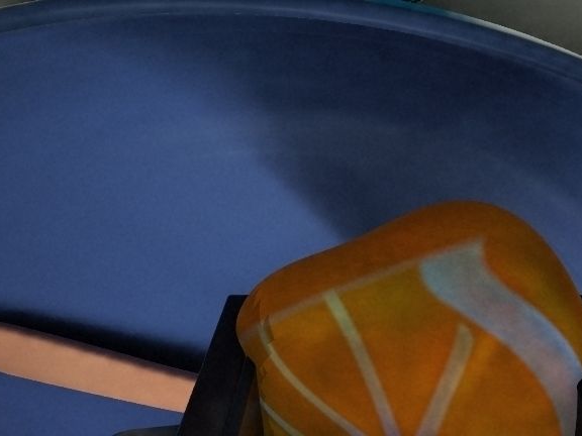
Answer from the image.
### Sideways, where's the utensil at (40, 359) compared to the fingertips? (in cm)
8.9 left

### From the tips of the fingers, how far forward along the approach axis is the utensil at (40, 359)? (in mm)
37

